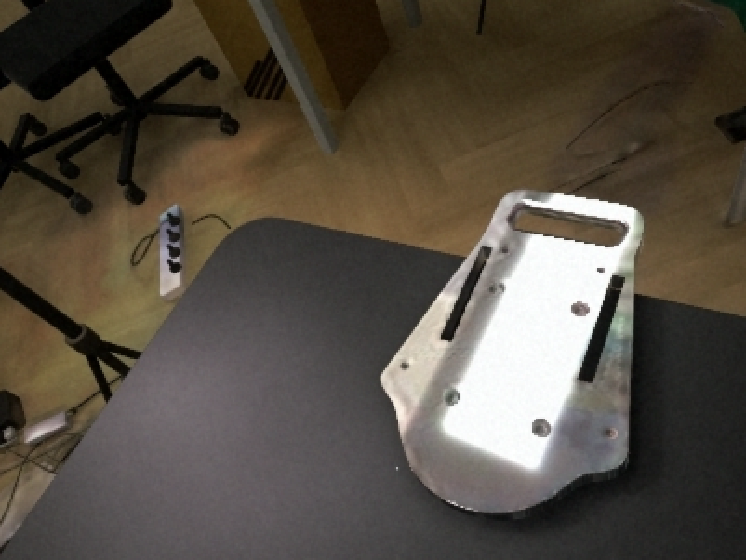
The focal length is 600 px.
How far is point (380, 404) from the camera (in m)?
0.485
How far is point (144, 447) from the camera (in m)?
0.521
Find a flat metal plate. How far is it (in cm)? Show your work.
Position in the image: (503, 363)
Edges: (402, 346), (630, 363)
Span in the image = √((630 - 402)² + (363 - 346)²) = 229 px
Actual span ≈ 17.3 cm
Depth = focal length · actual span / span in the image = 600 · 17.3 / 229 = 45.3 cm
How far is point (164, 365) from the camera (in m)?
0.568
